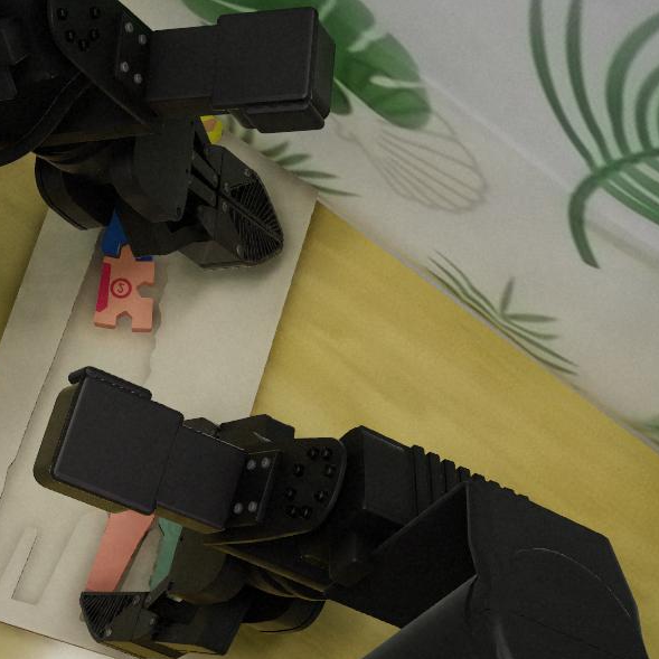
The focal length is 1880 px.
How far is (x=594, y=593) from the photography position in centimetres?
64.0

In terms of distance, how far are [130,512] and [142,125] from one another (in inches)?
8.94

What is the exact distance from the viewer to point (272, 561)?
757mm

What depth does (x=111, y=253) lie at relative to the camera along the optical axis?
0.985 metres

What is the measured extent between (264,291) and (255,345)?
30 mm

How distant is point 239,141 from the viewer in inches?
39.77

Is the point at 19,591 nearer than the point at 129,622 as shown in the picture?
No

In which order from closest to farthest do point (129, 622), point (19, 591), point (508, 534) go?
point (508, 534) → point (129, 622) → point (19, 591)

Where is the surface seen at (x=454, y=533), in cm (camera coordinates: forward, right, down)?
(67.2, 4.5, 7.3)

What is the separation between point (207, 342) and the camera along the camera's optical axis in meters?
0.975

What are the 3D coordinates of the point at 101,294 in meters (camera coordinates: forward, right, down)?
(0.973, -0.118, -0.018)

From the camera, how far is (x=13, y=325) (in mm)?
968

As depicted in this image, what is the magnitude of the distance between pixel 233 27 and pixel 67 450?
0.195 meters

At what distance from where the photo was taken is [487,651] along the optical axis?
23.60 inches

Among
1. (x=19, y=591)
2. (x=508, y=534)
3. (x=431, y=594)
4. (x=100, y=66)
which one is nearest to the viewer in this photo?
(x=508, y=534)

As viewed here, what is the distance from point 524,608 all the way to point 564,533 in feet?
0.180

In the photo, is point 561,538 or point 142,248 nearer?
point 561,538

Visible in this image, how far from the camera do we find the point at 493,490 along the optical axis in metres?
0.648

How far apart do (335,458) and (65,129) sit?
21.4 cm

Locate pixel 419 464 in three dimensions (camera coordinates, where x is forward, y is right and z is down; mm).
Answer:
(710, 34, 51)

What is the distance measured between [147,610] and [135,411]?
0.521 feet

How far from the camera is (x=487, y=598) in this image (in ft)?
1.997

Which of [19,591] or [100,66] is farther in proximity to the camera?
[19,591]
